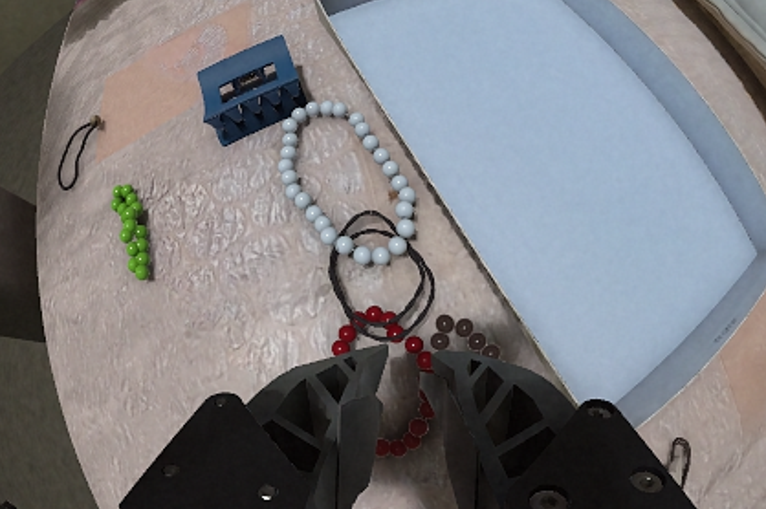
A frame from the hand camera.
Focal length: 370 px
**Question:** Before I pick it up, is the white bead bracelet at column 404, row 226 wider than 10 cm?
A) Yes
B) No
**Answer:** B)

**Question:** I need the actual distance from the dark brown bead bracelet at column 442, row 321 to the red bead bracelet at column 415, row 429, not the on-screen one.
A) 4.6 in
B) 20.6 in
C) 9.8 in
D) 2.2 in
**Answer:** D)

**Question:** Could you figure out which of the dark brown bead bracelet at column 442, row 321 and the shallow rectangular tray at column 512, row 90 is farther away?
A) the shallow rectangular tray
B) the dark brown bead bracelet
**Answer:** A)

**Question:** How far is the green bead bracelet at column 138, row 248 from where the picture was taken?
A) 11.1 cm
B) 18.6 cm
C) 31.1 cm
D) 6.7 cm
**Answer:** B)

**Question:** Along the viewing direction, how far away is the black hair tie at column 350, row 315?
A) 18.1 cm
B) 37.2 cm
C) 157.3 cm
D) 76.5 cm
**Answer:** A)

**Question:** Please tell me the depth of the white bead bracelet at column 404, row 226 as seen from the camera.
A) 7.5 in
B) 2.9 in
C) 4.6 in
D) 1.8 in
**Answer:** A)

